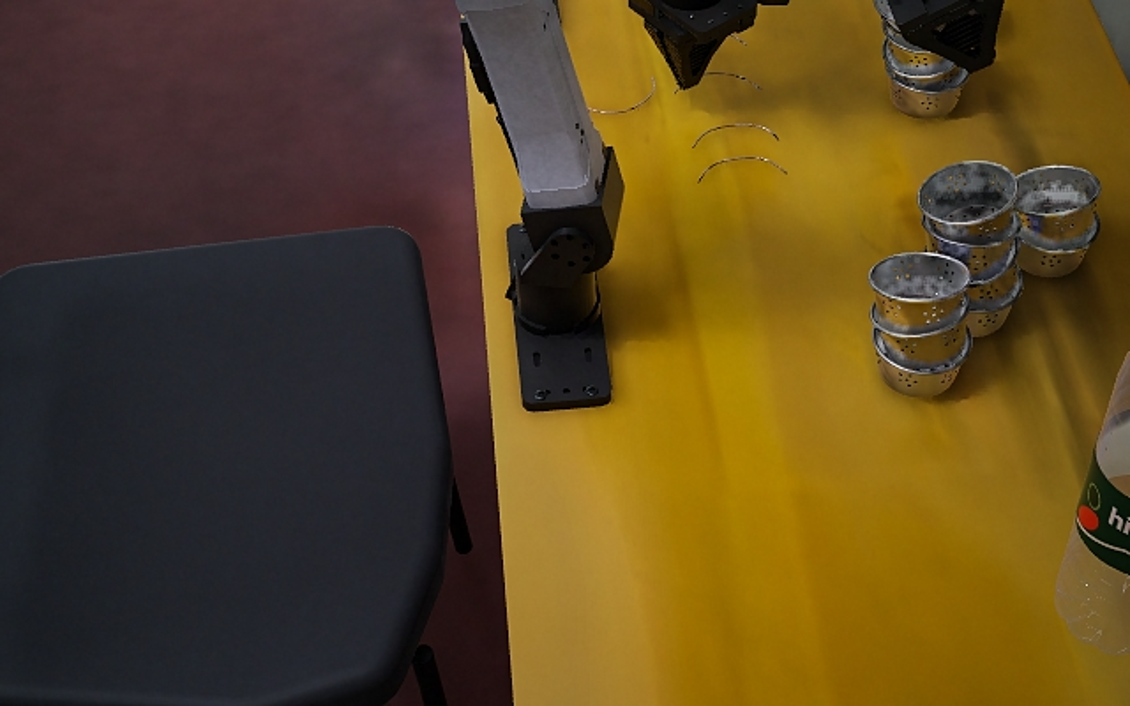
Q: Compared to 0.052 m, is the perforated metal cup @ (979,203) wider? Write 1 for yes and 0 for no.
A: 1
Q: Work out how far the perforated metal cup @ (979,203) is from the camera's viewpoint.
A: Approximately 1.37 m
